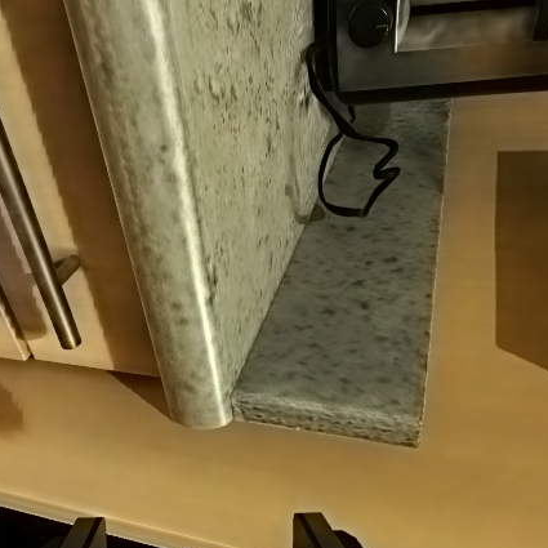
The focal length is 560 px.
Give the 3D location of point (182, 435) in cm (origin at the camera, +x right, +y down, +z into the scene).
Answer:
(-5.4, 9.5, 30.9)

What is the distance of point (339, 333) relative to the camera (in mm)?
346

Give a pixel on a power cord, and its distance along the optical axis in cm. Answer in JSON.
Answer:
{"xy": [392, 173], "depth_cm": 33.0}

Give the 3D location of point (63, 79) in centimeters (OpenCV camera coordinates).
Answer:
(-9.4, -8.3, 25.0)

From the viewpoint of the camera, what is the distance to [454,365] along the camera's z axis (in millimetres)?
348

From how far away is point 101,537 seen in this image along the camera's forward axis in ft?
0.42

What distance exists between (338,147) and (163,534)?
44.0cm

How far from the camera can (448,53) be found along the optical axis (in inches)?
16.71

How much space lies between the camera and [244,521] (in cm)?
25.9

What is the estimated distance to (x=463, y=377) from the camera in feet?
1.11

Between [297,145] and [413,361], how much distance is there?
18.1cm

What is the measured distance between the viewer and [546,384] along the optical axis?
1.084 ft

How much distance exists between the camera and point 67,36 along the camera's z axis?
0.24 metres
